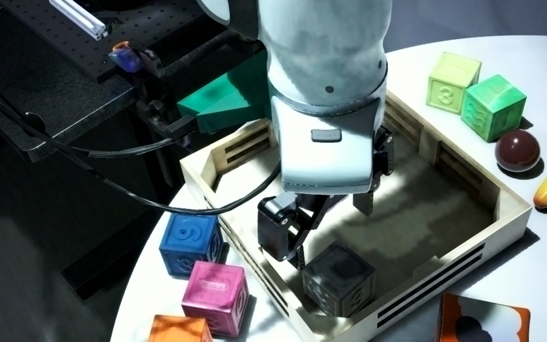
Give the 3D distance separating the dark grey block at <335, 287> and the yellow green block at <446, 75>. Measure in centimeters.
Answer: 35.2 centimeters
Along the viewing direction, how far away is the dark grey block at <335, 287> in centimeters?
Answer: 64.6 centimeters
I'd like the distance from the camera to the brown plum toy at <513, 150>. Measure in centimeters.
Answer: 76.9 centimeters
